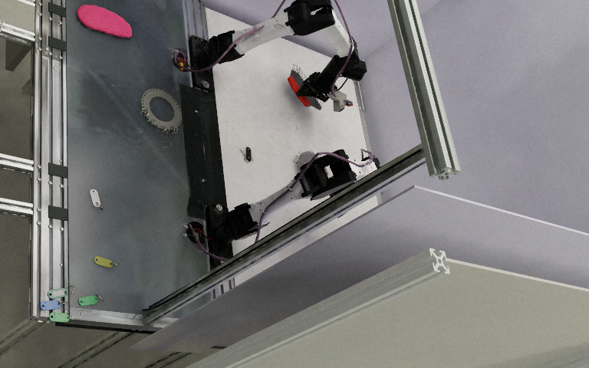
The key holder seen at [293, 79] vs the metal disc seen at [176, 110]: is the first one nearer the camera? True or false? False
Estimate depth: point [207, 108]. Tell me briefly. I'd estimate 2.47 metres.
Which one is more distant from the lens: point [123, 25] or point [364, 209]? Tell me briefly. My answer is point [364, 209].
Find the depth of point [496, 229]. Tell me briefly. Close to 1.61 metres.
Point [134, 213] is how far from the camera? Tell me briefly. The depth is 2.11 metres.
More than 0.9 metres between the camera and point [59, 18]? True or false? True
